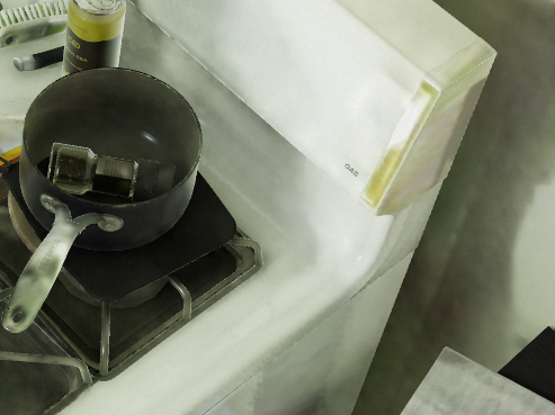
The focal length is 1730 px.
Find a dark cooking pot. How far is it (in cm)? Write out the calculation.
Pixel: (135, 99)
Edges: (22, 195), (183, 213)
Span in pixels = √((183 − 22)² + (213 − 195)²) = 162 px
Actual span ≈ 14.9 cm
Distance = focal length × actual span / span in pixels = 1730 × 14.9 / 162 = 159.1 cm
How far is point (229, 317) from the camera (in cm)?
163.6
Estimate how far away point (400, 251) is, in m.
1.71
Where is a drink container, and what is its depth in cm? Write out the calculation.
Pixel: (88, 5)
Edges: (66, 24), (122, 29)
Span in pixels = √((122 − 66)² + (29 − 24)²) = 56 px
Actual span ≈ 5.5 cm
Distance = focal length × actual span / span in pixels = 1730 × 5.5 / 56 = 169.9 cm
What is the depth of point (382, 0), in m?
1.54
